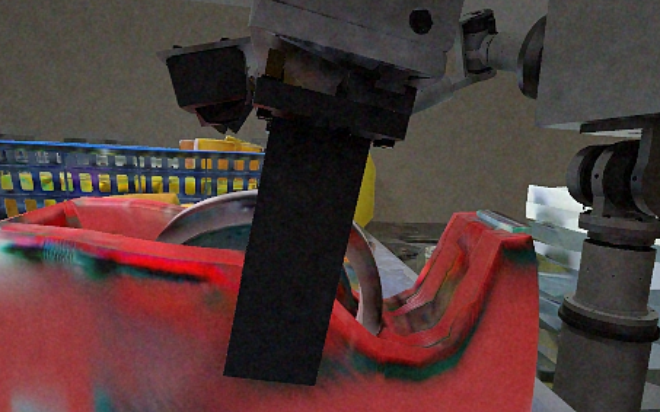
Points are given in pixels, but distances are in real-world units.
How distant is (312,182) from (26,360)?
0.326 ft

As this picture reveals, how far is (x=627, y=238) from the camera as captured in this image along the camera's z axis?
594mm

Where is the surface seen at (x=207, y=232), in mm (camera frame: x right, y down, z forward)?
(-43, 9, 145)

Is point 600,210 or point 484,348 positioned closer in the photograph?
point 484,348

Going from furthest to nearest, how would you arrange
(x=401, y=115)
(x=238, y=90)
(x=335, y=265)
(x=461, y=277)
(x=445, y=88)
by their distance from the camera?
(x=445, y=88) > (x=461, y=277) > (x=238, y=90) > (x=335, y=265) > (x=401, y=115)

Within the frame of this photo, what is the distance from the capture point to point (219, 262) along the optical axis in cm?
12.9

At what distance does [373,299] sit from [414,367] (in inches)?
1.16

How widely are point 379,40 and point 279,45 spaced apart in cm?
2.3

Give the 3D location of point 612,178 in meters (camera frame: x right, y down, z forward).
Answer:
(0.430, -0.042, 0.594)

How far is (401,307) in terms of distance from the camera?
0.603 feet

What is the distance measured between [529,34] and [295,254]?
835 millimetres

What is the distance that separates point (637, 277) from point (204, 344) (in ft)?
2.28

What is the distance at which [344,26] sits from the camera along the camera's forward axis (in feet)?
0.28

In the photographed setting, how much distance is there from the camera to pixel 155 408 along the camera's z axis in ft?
0.41

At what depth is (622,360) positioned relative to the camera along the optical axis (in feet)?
1.95

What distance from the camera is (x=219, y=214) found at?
0.465ft

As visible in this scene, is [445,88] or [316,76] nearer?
[316,76]

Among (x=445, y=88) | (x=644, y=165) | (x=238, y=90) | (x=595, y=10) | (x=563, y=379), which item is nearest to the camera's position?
(x=238, y=90)

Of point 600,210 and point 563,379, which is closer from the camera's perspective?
point 600,210

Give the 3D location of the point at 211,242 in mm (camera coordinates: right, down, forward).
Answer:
(-42, 13, 144)

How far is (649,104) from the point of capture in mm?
509

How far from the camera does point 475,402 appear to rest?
144 mm
